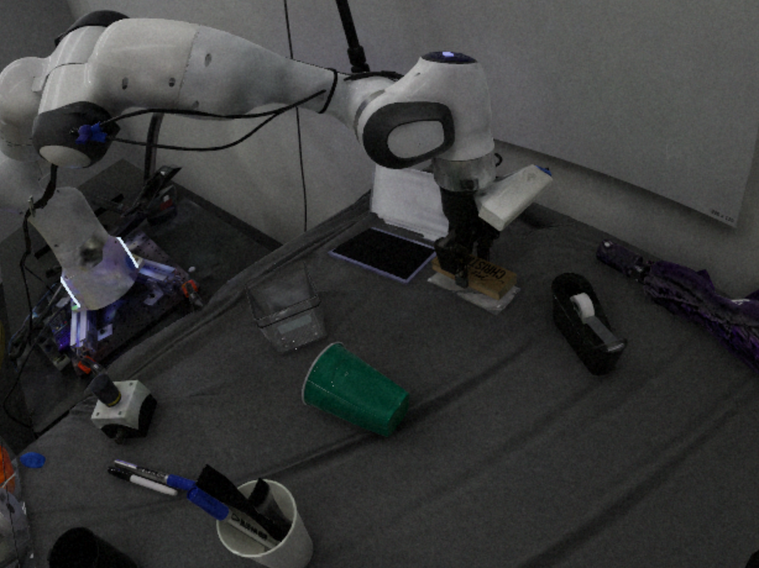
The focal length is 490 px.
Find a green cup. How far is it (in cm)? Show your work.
Position in the image: (347, 374)
Opposite edges: (311, 364), (396, 428)
Apparent size = √((396 − 311)² + (428 − 364)²) = 106 px
True size ≈ 13.8 cm
Distance = focal length × true size ÷ apparent size = 490 × 13.8 ÷ 106 = 63.8 cm
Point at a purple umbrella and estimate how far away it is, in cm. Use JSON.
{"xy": [754, 332], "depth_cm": 49.0}
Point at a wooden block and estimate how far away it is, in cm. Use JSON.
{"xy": [495, 275], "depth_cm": 72.3}
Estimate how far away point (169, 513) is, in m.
0.637
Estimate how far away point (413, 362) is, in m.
0.709
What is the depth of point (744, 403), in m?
0.493
